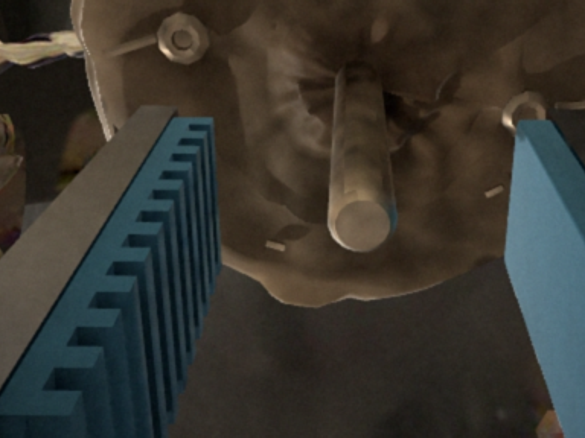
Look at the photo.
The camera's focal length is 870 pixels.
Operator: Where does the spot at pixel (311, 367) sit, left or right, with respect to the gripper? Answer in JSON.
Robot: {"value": "left"}
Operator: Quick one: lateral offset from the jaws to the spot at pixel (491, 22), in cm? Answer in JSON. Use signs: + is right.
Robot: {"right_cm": 1.9}
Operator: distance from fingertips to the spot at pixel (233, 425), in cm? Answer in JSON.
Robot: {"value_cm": 22.3}
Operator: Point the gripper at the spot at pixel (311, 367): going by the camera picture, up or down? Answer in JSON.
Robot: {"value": "down"}
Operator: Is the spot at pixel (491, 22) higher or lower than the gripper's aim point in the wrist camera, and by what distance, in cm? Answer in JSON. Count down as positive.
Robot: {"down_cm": -0.7}
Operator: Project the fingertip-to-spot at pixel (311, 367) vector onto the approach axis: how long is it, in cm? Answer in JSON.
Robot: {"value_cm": 13.2}
